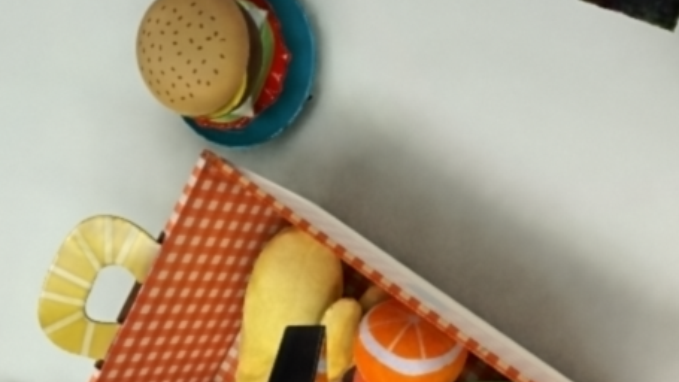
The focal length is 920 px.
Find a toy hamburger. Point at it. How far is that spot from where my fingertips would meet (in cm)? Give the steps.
Where the fingertips would meet: pixel (557, 345), depth ≈ 17.5 cm
Toy hamburger: pixel (181, 75), depth ≈ 47.4 cm
Ahead = object depth − fingertip depth = 47.4 − 17.5 = 29.9 cm
Right of the fingertips ≈ -14.3 cm
Down from the fingertips ≈ -11.4 cm
Straight-line distance = √(ahead² + right² + down²) = √(29.9² + (-14.3)² + (-11.4)²) = 35.0 cm
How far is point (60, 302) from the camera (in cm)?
46.0
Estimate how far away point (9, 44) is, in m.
0.599
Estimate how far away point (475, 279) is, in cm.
49.9
